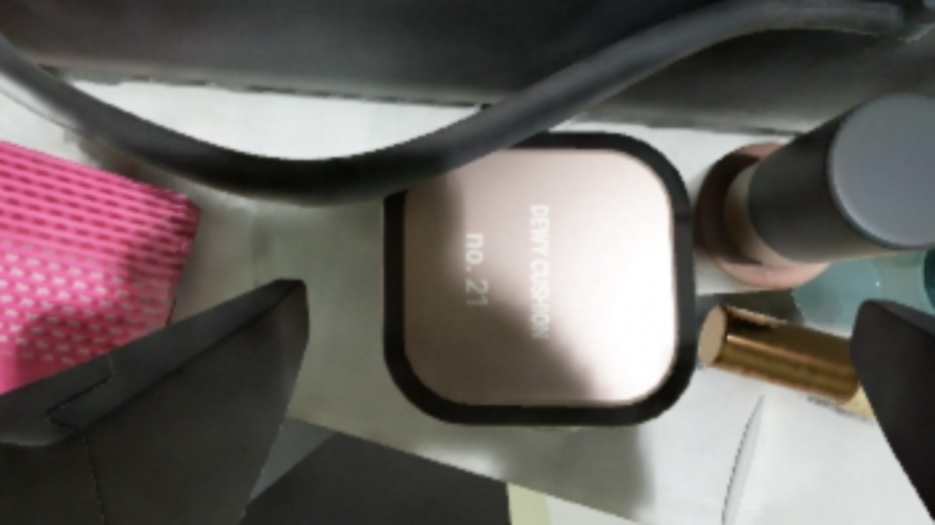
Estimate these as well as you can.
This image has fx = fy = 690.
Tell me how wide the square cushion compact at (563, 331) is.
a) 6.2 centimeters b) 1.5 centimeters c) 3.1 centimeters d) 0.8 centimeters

a

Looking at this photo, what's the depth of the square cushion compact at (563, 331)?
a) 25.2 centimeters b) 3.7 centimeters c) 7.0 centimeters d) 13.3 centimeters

d

